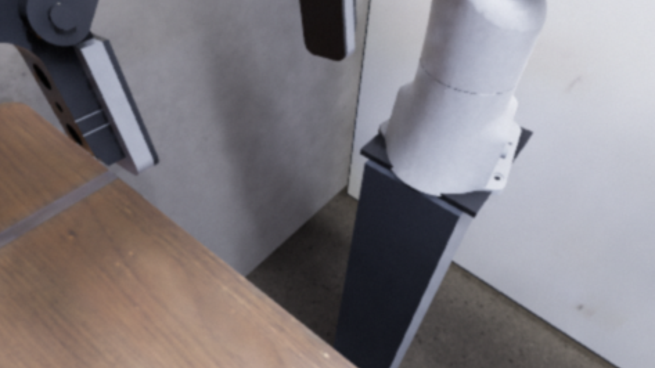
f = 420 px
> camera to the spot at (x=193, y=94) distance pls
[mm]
846 millimetres
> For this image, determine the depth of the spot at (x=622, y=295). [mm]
1059 millimetres
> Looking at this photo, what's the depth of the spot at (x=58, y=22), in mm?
90 millimetres
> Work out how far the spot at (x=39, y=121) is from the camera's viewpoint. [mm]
570 millimetres
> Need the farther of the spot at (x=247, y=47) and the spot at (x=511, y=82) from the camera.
The spot at (x=247, y=47)
